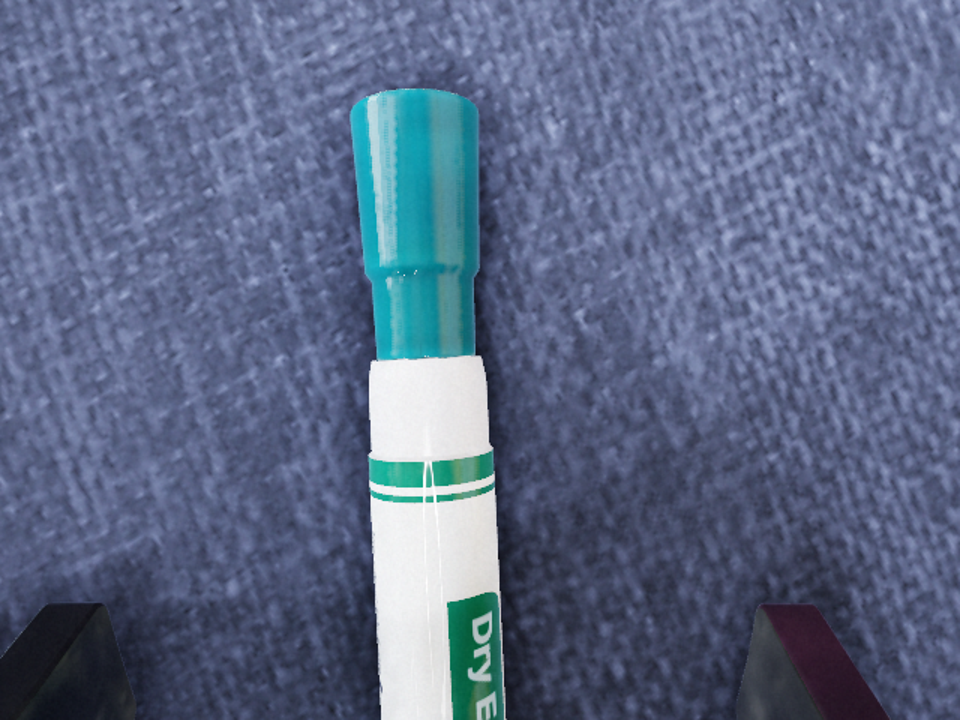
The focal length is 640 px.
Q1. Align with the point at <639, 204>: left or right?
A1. right

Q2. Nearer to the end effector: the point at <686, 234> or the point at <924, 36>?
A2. point at <686, 234>

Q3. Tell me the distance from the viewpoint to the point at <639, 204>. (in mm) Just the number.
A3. 102

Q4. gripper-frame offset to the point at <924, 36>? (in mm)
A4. 79 to the right; 80 up; 37 forward

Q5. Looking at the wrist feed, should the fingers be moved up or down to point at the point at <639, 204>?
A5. up

